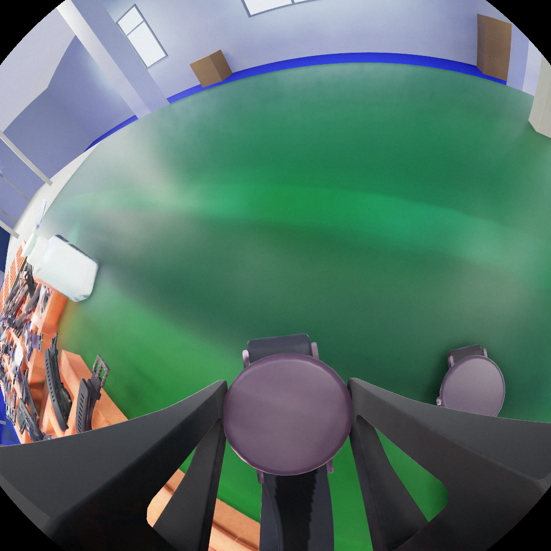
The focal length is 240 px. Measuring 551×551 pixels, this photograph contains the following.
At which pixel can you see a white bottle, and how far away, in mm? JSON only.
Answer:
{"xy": [74, 284], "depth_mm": 240}

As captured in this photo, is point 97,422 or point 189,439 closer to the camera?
point 189,439

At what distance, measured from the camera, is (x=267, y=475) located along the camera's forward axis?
0.063m

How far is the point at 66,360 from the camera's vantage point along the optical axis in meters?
0.188

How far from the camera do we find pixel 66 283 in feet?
0.752

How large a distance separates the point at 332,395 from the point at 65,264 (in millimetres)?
338

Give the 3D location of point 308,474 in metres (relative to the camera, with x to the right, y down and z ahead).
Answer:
(0.011, 0.070, 0.063)

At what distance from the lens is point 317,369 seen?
7.6 cm

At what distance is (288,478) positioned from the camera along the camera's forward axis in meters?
0.062

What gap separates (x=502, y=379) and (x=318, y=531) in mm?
125

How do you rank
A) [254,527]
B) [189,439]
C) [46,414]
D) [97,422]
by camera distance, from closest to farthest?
[189,439] < [254,527] < [97,422] < [46,414]

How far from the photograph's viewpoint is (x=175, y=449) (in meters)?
0.034

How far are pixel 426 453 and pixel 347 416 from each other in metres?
0.042

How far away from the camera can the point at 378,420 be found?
51mm

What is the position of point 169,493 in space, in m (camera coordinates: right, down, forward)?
(-0.071, 0.145, 0.100)

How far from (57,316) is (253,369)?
0.407m

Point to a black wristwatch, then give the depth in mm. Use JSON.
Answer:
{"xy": [92, 384], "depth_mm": 147}

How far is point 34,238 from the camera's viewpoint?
0.621ft
